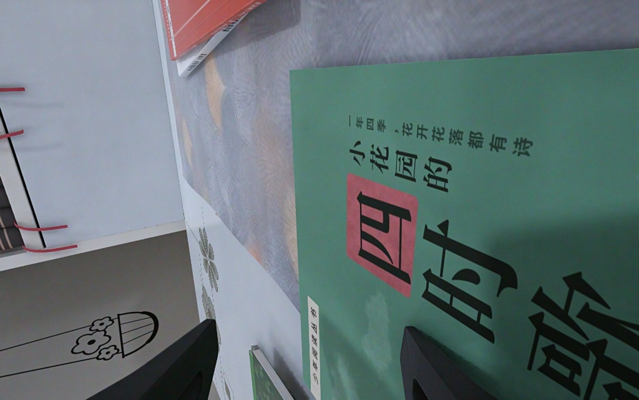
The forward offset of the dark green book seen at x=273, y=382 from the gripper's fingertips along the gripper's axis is 3.0 in.
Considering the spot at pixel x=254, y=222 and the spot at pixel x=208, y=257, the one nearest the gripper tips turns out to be the spot at pixel x=254, y=222.
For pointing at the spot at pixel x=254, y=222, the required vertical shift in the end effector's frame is down.
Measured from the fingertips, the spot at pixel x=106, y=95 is 17.7 in away.
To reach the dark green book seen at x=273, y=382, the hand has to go left.
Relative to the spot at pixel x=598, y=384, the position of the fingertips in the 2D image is higher.
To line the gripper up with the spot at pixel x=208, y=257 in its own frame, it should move 5.6 in left and 5.9 in down.
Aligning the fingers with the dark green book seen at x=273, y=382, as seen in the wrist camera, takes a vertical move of 4.5 in down.
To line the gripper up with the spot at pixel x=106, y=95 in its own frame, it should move 10.6 in left and 1.4 in up.
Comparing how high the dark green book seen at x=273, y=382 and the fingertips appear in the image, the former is lower.
